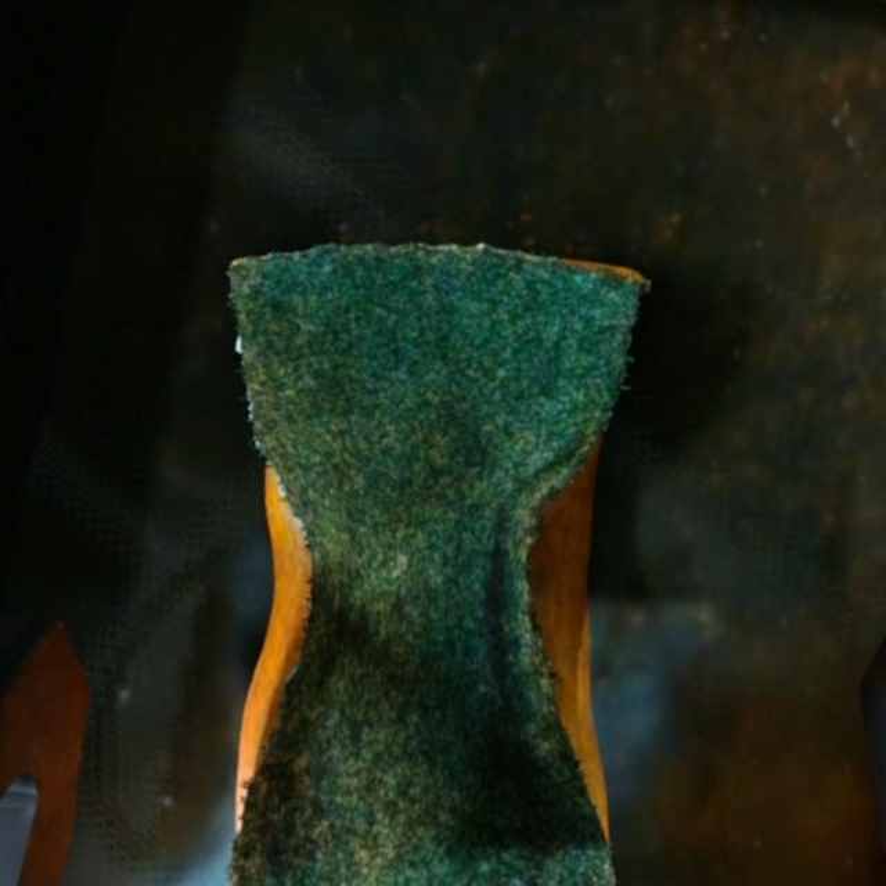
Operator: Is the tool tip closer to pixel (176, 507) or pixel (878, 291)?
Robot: Pixel (176, 507).
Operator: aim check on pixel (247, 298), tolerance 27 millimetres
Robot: No.
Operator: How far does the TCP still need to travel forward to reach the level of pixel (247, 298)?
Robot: 37 millimetres.
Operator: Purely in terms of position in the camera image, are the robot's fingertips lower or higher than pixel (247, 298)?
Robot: Lower.
